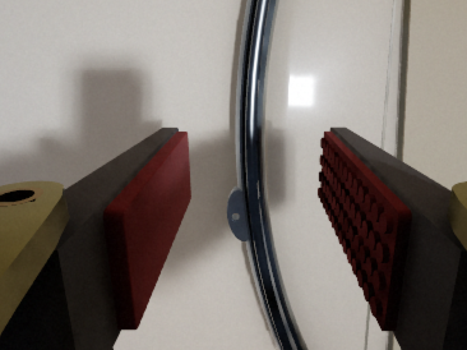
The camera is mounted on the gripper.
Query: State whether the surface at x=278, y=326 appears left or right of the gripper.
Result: Right, no doubt.
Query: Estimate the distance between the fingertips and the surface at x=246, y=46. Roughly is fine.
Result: 7 cm away.
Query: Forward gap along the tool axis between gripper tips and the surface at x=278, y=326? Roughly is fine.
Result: Estimated 3 cm.
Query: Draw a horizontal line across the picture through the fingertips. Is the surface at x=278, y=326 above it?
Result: No.
